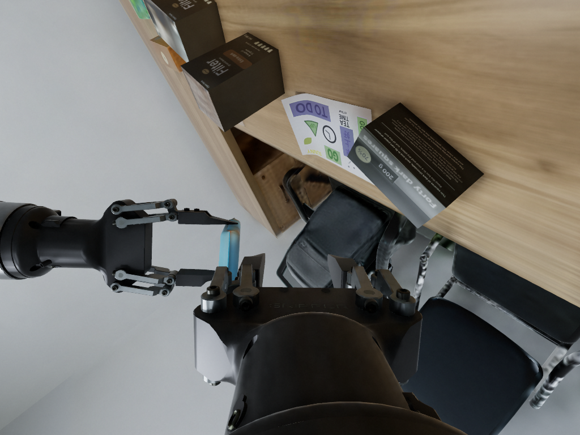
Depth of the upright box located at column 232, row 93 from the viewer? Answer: 0.498 metres
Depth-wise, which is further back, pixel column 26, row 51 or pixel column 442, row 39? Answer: Pixel column 26, row 51
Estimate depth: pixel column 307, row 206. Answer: 1.461 metres
